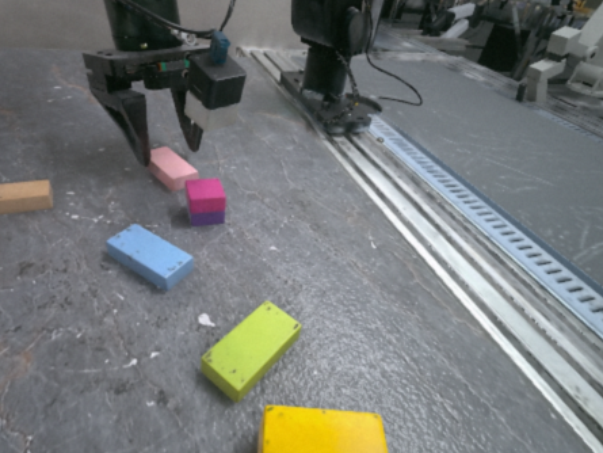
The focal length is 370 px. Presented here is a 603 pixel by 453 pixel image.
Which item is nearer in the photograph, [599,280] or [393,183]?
[599,280]

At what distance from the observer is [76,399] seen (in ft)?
0.607

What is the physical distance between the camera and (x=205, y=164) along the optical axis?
1.303ft

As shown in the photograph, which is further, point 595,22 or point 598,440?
point 595,22

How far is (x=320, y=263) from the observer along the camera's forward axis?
0.997ft

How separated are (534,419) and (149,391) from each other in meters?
0.229

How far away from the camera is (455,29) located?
1.303m

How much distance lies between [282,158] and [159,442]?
1.071ft

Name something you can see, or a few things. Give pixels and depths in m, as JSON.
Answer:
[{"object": "lime green wood block", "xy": [248, 358], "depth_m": 0.208}, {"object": "blue wood block", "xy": [142, 258], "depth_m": 0.253}, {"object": "pink wood block", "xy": [161, 162], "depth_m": 0.358}, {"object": "magenta wood cube", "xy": [209, 194], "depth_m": 0.301}, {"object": "natural wood block", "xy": [3, 197], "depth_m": 0.278}]

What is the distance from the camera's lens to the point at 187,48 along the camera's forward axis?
32.6 centimetres

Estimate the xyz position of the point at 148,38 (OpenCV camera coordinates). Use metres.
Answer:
(-0.126, -0.152, 0.294)

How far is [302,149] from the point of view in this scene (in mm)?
464

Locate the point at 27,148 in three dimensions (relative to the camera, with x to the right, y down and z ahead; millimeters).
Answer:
(-288, -81, 365)

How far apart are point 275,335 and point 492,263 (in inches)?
8.96

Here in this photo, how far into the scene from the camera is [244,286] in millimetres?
269

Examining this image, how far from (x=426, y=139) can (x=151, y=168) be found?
1.225ft

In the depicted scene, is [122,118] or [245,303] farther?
[122,118]

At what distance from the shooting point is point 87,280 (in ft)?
0.812
